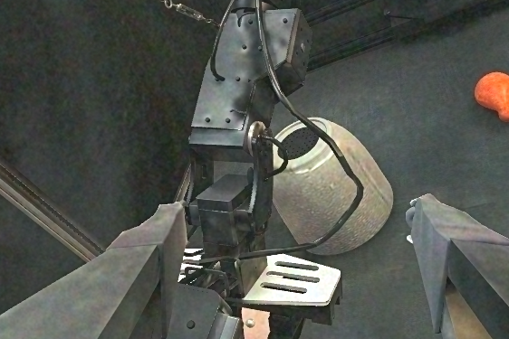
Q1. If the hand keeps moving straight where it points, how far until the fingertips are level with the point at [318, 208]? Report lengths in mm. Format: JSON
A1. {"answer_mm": 250}

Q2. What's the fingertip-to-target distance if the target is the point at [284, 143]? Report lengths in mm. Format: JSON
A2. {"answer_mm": 366}

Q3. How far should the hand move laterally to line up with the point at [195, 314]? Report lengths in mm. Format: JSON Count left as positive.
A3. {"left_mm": 65}

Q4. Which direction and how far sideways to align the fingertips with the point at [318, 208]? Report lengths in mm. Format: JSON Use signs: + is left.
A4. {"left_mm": -20}

